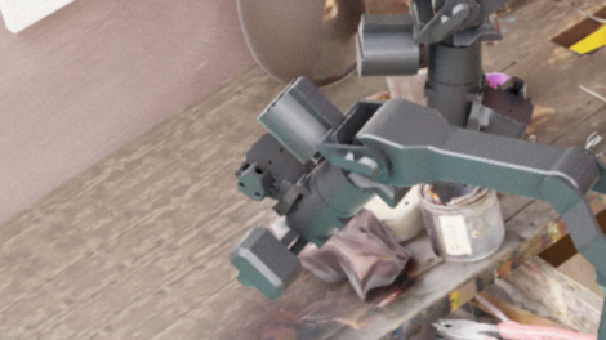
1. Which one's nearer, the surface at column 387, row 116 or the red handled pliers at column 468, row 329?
surface at column 387, row 116
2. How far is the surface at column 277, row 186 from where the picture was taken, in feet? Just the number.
9.3
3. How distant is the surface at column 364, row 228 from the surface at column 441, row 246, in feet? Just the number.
0.3
